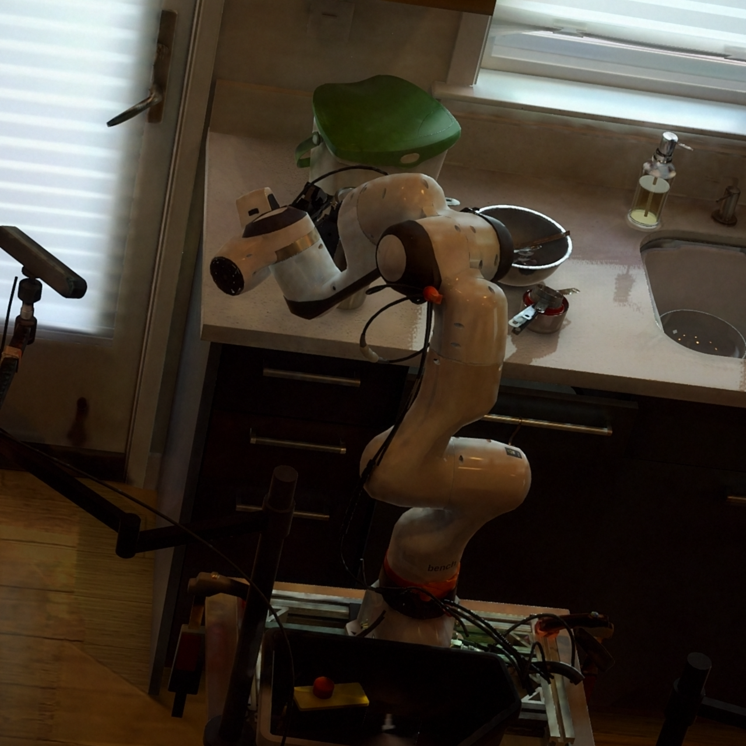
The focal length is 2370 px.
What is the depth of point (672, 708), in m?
3.155
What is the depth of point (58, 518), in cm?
497.5
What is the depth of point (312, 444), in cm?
421.8
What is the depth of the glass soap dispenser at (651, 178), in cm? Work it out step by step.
Physical size ≈ 6.6 cm
Edges: (639, 172), (671, 187)
Size in the image = sqrt((671 - 639)^2 + (187 - 172)^2) = 35 px
Depth = focal length * physical size / size in the image = 2370 * 6.6 / 35 = 446.9 cm
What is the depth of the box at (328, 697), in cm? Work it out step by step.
Physical size ≈ 7.6 cm
Edges: (326, 677), (331, 729)
Size in the image = sqrt((331 - 326)^2 + (729 - 677)^2) = 52 px
Depth = focal length * physical size / size in the image = 2370 * 7.6 / 52 = 346.4 cm
